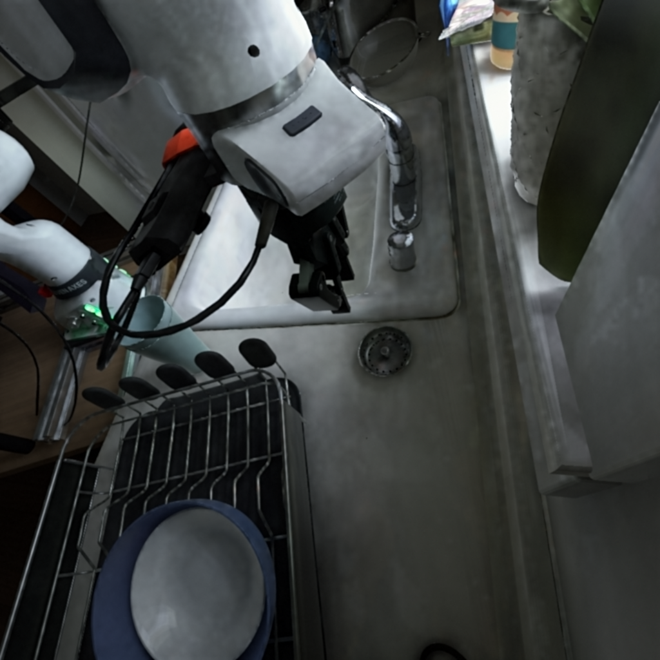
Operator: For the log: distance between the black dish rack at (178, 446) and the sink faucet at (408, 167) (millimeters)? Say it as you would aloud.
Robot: six hundred nineteen millimetres
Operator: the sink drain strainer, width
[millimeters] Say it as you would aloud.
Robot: seventy-eight millimetres
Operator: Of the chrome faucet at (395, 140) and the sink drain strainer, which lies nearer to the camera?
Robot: the sink drain strainer
